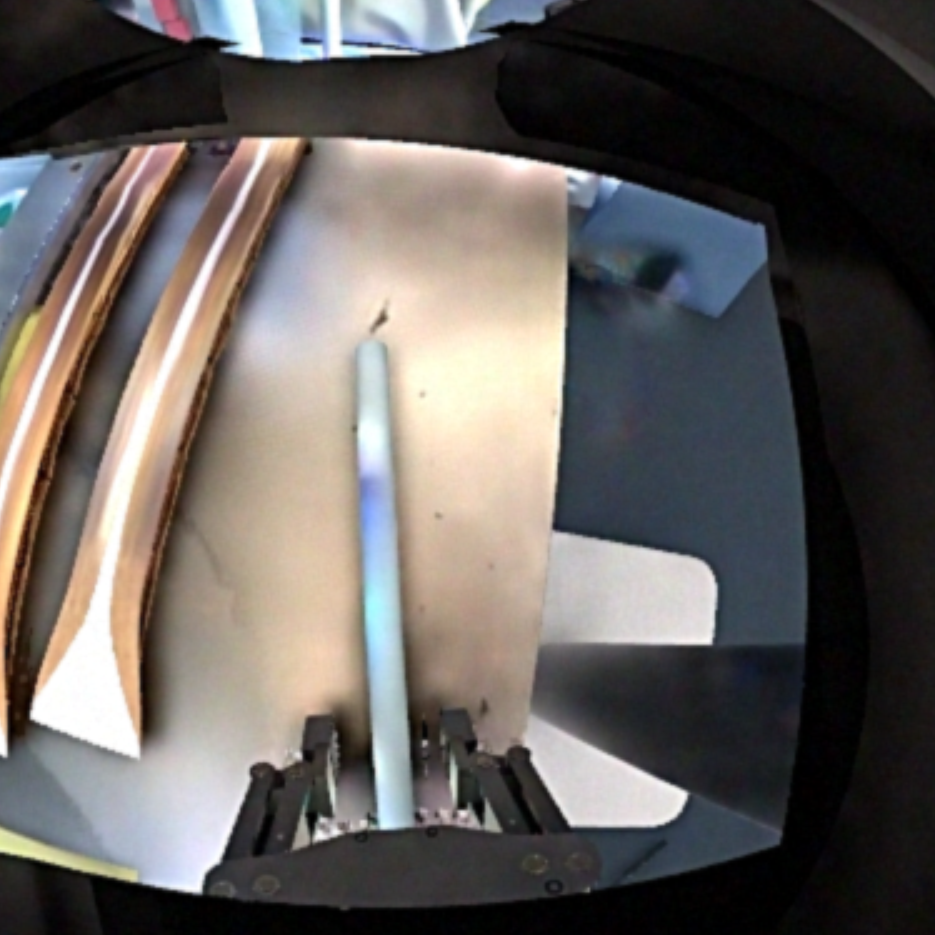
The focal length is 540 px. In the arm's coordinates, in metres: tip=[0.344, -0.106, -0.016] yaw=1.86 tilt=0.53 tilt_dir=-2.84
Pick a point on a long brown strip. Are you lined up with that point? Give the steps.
Long brown strip: pixel (238, 218)
Where the gripper would land: (387, 721)
Error right in the image ~ -0.060 m
Error up in the image ~ 0.216 m
Image right, in the arm's axes = (cos(yaw), sin(yaw)) = (cos(1.86), sin(1.86)) = (-0.285, 0.958)
Image up, in the arm's axes = (-sin(yaw), cos(yaw)) = (-0.958, -0.285)
Move = error right * image right + error up * image up = -0.060 * (-0.285, 0.958) + 0.216 * (-0.958, -0.285) = (-0.190, -0.119) m
Goal = tip + move = (0.344, -0.106) + (-0.190, -0.119) = (0.154, -0.225) m
Length of the move = sqrt((-0.190)**2 + (-0.119)**2) = 0.224 m
Lined up (within 0.02 m)? 0.224 >= 0.02, so no
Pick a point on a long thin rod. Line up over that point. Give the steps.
Long thin rod: pixel (376, 383)
Where the gripper would land: (387, 721)
Error right in the image ~ 0.003 m
Error up in the image ~ 0.124 m
Image right, in the arm's axes = (cos(yaw), sin(yaw)) = (cos(1.86), sin(1.86)) = (-0.285, 0.958)
Image up, in the arm's axes = (-sin(yaw), cos(yaw)) = (-0.958, -0.285)
Move = error right * image right + error up * image up = 0.003 * (-0.285, 0.958) + 0.124 * (-0.958, -0.285) = (-0.120, -0.032) m
Goal = tip + move = (0.344, -0.106) + (-0.120, -0.032) = (0.224, -0.138) m
Length of the move = sqrt((-0.120)**2 + (-0.032)**2) = 0.124 m
Lined up to begin with (within 0.02 m)? 0.124 >= 0.02, so no
